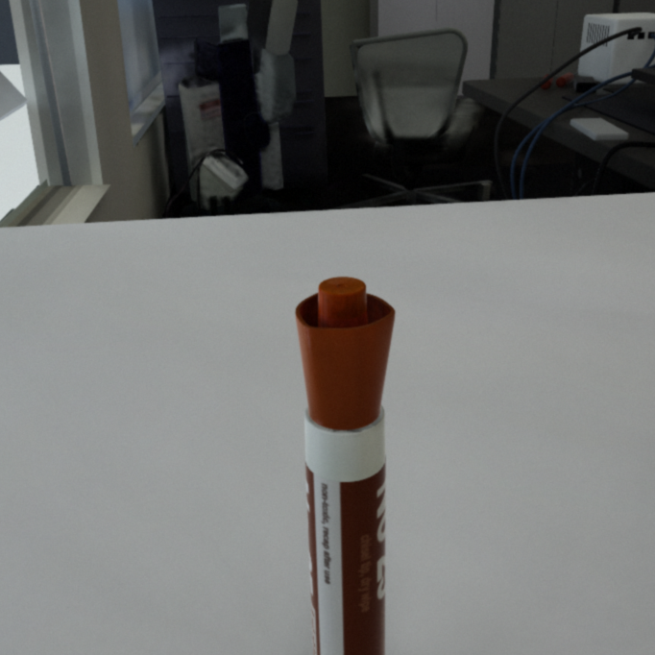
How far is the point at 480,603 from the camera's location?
237 millimetres

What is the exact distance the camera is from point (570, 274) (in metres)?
0.48

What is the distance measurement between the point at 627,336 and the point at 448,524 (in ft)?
0.61

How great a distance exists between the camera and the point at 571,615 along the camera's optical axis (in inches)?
9.11

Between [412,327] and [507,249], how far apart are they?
0.15 meters

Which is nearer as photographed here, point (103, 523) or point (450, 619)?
point (450, 619)

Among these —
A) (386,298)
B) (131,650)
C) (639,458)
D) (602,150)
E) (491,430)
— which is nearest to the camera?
(131,650)

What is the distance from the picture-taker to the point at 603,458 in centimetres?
30.3

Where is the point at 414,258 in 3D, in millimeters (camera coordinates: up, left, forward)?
(47, -60, 514)

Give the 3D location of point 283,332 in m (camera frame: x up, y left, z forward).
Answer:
(-0.003, 0.024, 0.415)

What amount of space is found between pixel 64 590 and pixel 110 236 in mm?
370

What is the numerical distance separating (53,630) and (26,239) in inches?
15.84

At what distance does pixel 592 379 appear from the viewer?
0.36m

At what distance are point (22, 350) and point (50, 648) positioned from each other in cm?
21.4

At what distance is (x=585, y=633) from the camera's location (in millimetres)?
225

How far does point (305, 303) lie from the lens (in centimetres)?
15.1

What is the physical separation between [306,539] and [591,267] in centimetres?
31.1

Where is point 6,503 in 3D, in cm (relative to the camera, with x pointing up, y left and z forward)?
(-6.8, 12.3, 28.8)

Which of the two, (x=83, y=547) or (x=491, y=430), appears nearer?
(x=83, y=547)

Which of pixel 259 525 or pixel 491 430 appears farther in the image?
pixel 491 430

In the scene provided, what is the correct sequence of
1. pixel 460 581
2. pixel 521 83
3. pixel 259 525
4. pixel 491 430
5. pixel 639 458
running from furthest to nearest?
pixel 521 83 > pixel 491 430 > pixel 639 458 > pixel 259 525 > pixel 460 581

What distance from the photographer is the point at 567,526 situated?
26.8 centimetres

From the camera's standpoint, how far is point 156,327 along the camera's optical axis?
1.395 ft
